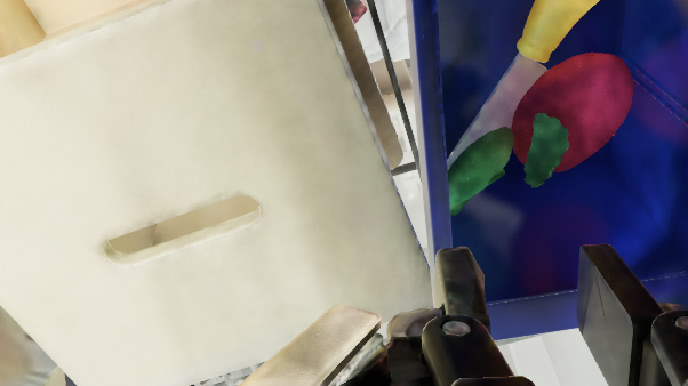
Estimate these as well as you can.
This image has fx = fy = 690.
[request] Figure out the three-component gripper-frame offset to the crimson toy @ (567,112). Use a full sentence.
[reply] Relative to the gripper's fingertips, the crimson toy @ (567,112) is positioned 4.8 cm right, 1.4 cm up and 14.6 cm forward.
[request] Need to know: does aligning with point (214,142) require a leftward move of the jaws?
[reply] yes
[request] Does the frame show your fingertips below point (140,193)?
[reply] Yes.
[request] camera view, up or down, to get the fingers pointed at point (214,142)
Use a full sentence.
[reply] To aim directly at point (214,142), the end effector must shift, in its own camera frame, up.
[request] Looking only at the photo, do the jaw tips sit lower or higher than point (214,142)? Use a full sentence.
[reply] In the photo, the jaw tips appear lower than point (214,142).
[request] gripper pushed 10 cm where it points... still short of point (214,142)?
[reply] no
